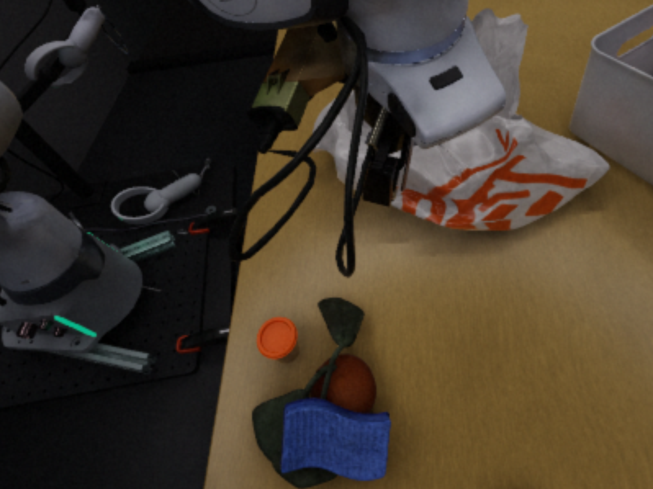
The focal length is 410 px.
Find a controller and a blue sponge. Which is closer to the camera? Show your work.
Controller: at (192, 180), depth ~ 84.2 cm
Blue sponge: at (364, 458), depth ~ 42.2 cm
Compare the depths: 42.2 < 84.2
Closer to the camera: blue sponge
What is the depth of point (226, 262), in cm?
74.9
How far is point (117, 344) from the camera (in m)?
0.667
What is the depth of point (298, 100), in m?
0.307
